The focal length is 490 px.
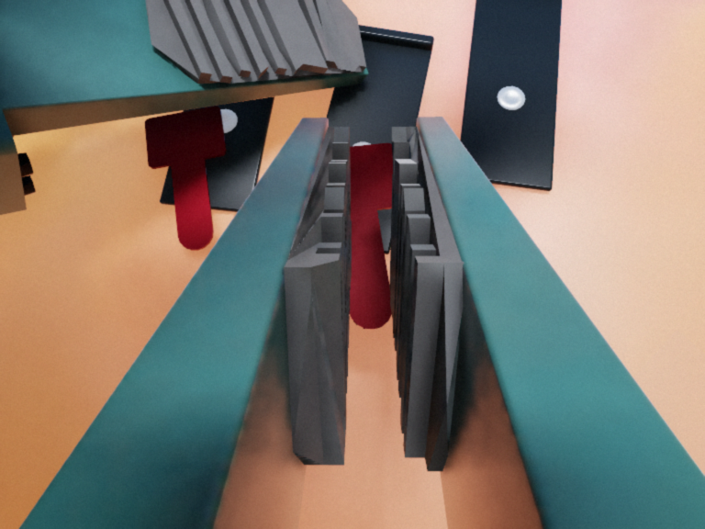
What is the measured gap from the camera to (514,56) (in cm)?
12.3

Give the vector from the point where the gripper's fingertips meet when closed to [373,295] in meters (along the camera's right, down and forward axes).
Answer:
(0.000, 0.017, 0.007)

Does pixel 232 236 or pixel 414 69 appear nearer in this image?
pixel 232 236

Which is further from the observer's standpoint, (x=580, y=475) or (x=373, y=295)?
(x=373, y=295)

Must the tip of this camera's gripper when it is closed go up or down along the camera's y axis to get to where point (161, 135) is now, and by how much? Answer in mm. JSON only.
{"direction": "up", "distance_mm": 20}

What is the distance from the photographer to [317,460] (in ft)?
0.152

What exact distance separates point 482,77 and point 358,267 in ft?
0.213

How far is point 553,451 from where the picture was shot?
2.3 centimetres

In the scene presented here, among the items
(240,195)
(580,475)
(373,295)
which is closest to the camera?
(580,475)

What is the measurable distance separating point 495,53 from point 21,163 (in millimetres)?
107

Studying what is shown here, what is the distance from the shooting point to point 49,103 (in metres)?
0.080

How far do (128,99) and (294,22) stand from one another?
1.60 inches

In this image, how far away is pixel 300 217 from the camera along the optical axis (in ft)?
0.149

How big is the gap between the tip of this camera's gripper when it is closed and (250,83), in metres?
0.041

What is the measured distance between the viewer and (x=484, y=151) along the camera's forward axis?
11.5 cm

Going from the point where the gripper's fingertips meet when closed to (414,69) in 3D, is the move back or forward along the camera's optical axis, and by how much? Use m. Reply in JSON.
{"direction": "forward", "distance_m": 0.043}

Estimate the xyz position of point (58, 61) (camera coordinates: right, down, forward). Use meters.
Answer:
(-0.050, -0.034, 0.083)

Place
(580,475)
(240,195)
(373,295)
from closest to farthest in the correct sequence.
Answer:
(580,475), (373,295), (240,195)

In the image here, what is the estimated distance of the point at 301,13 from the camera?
10.8cm

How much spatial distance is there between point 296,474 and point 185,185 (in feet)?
0.286

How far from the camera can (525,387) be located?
26mm

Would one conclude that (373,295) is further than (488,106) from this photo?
No

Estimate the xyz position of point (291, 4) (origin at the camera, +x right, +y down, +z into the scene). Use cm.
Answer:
(-1.3, -5.7, 10.8)

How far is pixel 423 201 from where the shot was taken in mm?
49

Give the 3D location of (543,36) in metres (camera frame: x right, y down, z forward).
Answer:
(0.048, -0.058, 0.124)

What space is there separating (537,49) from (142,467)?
0.131 m
